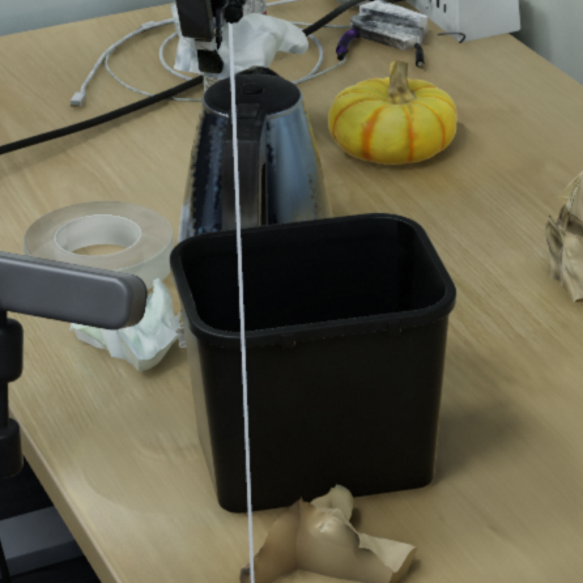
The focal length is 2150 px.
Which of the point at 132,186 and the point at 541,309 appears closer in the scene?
the point at 541,309

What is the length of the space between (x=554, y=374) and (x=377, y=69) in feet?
1.956

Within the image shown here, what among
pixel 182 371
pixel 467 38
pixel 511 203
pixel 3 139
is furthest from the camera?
pixel 467 38

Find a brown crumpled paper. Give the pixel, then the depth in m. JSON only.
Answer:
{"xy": [348, 550], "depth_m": 1.472}

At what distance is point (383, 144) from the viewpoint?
1987mm

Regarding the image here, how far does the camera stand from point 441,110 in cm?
200.7

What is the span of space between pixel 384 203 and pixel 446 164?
9.7 centimetres

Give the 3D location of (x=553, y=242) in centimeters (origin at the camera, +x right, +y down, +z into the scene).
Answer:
(22.1, -4.1, 181.6)

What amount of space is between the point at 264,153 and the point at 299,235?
0.127 m

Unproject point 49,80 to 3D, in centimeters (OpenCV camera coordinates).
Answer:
(-24.9, -21.7, 220.4)

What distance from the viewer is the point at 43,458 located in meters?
1.617

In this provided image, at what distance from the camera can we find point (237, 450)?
4.968 feet

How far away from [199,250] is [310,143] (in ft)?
0.666

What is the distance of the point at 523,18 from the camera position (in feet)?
7.704

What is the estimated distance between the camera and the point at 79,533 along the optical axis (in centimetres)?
155.9

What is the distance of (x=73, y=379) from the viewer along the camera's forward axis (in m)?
1.710

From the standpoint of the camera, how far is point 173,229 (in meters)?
1.922

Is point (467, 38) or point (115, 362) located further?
point (467, 38)
